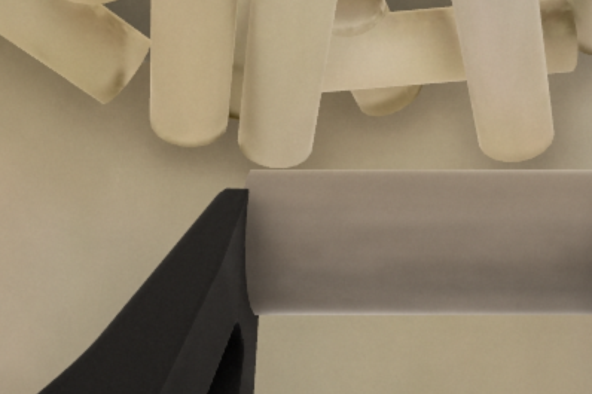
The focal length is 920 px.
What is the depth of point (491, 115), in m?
0.195
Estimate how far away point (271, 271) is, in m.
0.100
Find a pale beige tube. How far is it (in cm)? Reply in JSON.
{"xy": [197, 61], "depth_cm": 18.6}
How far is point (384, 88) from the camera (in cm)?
21.5
